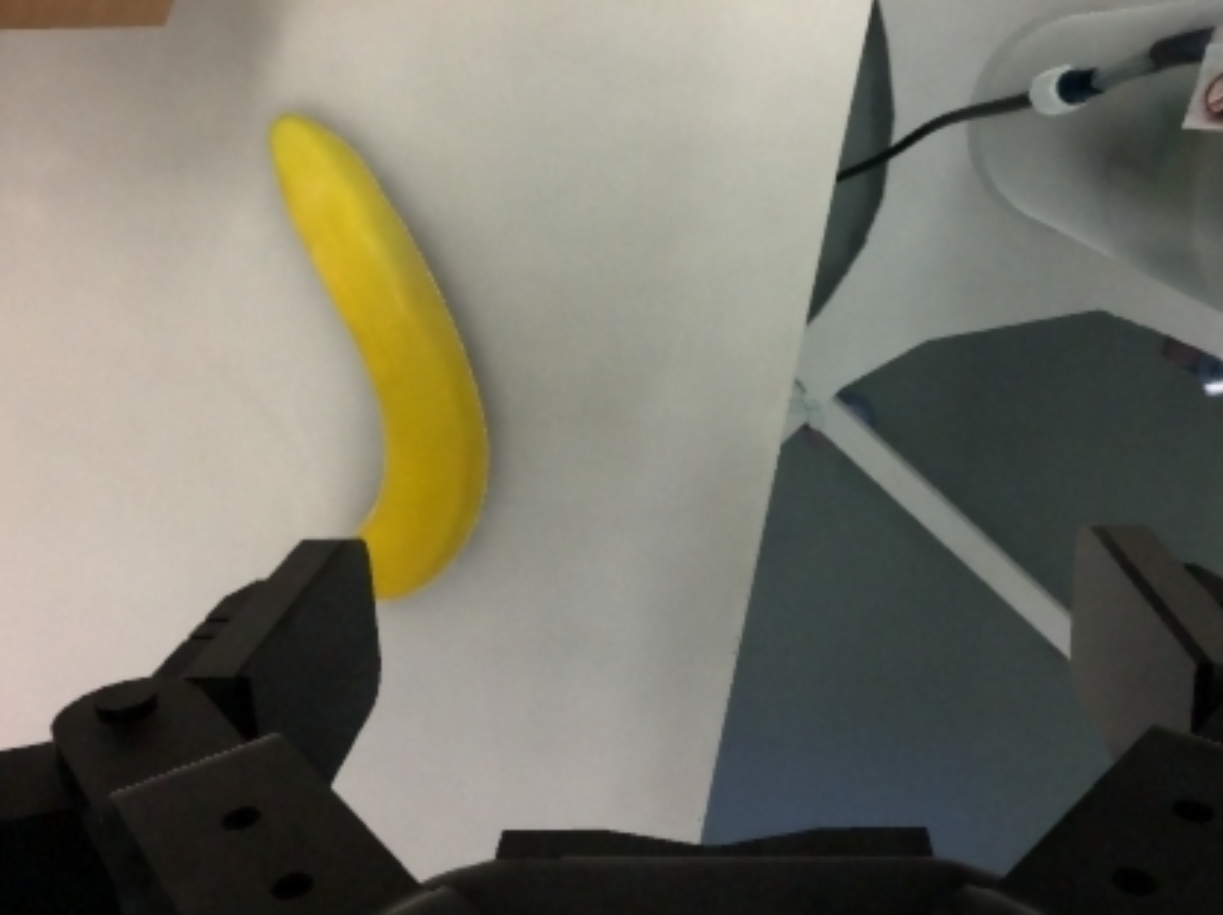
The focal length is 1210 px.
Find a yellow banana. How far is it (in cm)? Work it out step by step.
Position in the image: (332, 221)
Edge pixels: (346, 143), (441, 571)
Apparent size = √((441 - 346)² + (571 - 143)²) = 438 px
Actual size ≈ 16.3 cm
Depth = focal length · actual size / apparent size = 1210 · 16.3 / 438 = 45.0 cm
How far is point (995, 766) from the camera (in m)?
1.354
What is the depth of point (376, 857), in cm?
7.5
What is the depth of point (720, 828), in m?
1.385
